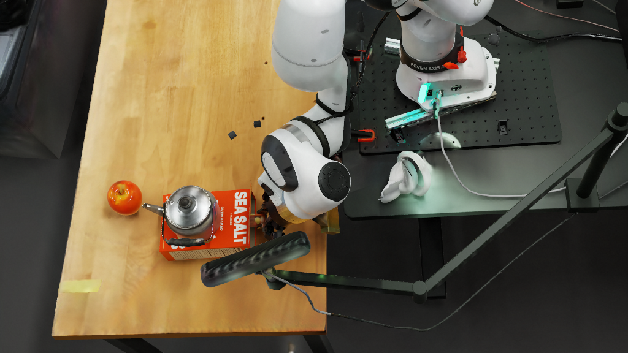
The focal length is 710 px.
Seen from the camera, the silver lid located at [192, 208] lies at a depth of 1.5 m.
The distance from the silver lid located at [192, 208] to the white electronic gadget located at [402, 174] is 0.5 m.
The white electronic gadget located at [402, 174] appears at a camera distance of 1.5 m.
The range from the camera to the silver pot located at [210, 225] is 1.5 m.
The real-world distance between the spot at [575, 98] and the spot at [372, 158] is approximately 0.5 m.
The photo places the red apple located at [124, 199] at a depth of 1.6 m.
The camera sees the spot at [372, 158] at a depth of 1.6 m.
